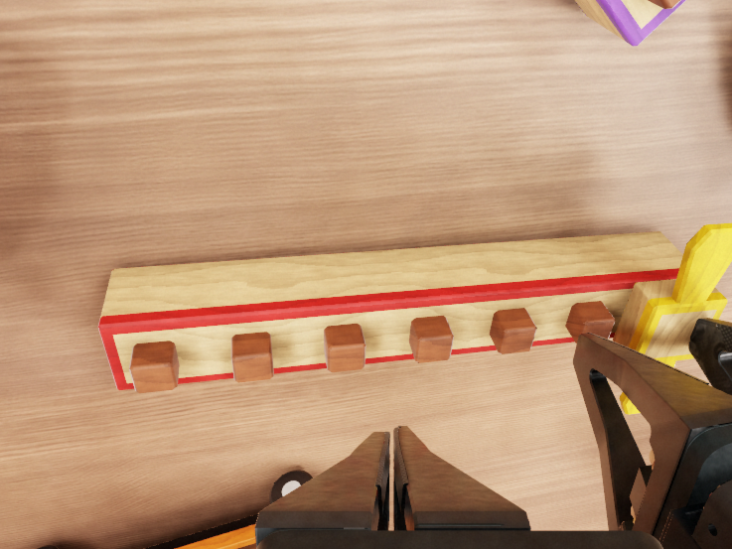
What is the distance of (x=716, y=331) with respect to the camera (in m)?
0.22

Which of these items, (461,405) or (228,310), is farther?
(461,405)

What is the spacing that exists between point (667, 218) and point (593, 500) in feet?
0.75

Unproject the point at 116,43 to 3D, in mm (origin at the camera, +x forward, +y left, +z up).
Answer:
(178, 72, 67)

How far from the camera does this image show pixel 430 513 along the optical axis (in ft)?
0.36

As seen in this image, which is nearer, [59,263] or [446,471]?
[446,471]

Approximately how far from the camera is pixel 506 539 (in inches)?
4.04

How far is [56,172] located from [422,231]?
129mm

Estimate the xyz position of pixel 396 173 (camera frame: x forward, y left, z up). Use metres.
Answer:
(0.221, -0.011, 0.037)

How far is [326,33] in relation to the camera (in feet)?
0.61

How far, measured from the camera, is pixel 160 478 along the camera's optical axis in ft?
1.00

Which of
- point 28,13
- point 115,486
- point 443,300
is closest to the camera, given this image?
point 28,13

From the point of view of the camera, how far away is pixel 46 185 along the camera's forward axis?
7.94 inches

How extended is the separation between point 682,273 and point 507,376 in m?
0.11

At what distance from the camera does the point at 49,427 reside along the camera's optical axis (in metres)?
0.27

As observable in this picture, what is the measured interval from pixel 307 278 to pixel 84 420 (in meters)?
0.13

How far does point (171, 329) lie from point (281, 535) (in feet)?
0.38

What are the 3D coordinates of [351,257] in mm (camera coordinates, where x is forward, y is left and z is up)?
(235, 6, 7)

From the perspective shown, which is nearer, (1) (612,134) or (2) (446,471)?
(2) (446,471)

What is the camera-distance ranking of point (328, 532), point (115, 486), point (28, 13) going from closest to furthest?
point (328, 532), point (28, 13), point (115, 486)

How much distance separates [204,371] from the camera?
0.22 meters

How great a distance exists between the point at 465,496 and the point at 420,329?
4.08 inches

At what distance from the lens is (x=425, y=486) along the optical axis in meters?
0.12
